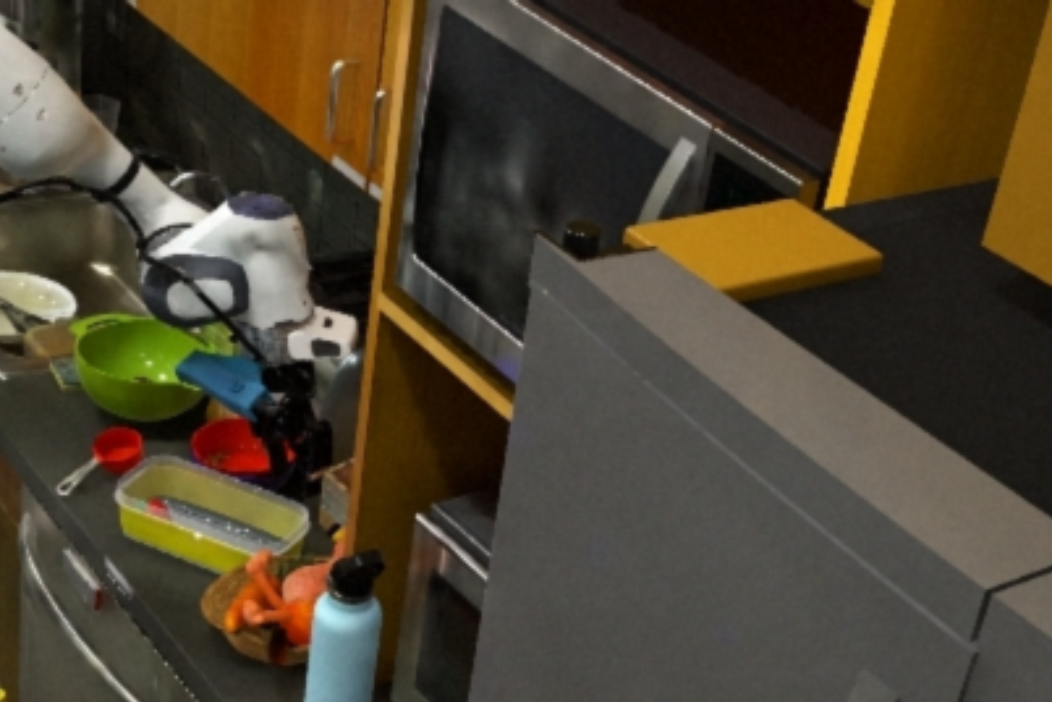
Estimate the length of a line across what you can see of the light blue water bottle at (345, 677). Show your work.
Actual size ≈ 7.3 cm
Endpoints: (306, 673), (373, 680)
Size in pixels = √((373 - 306)² + (680 - 673)²) = 67 px
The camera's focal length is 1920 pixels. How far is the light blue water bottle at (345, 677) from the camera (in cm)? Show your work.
Depth = focal length × actual size / size in pixels = 1920 × 7.3 / 67 = 209.2 cm
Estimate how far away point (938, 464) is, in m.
1.02
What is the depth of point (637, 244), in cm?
123.4
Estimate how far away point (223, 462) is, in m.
2.59
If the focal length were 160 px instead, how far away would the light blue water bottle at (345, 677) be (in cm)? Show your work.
Depth = focal length × actual size / size in pixels = 160 × 7.3 / 67 = 17.4 cm
